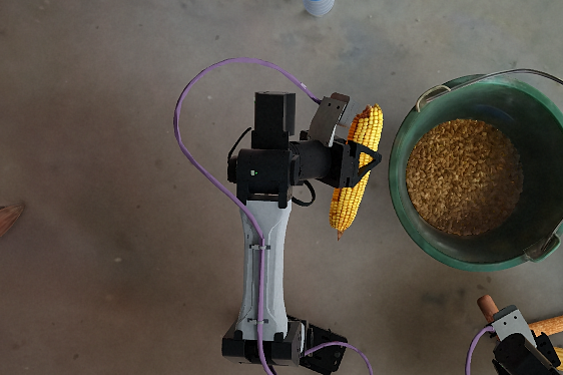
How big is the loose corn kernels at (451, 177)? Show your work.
True size ≈ 22.9 cm
Endpoints: (405, 177), (523, 177)
Size in the image = 523 - 405 = 118 px
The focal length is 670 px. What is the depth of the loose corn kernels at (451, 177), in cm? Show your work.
Distance = focal length × true size / size in the image = 670 × 22.9 / 118 = 130.0 cm
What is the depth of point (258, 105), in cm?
88.2
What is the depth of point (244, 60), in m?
0.909
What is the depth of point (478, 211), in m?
1.301
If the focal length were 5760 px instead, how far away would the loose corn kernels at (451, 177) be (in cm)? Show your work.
Distance = focal length × true size / size in the image = 5760 × 22.9 / 118 = 1117.8 cm
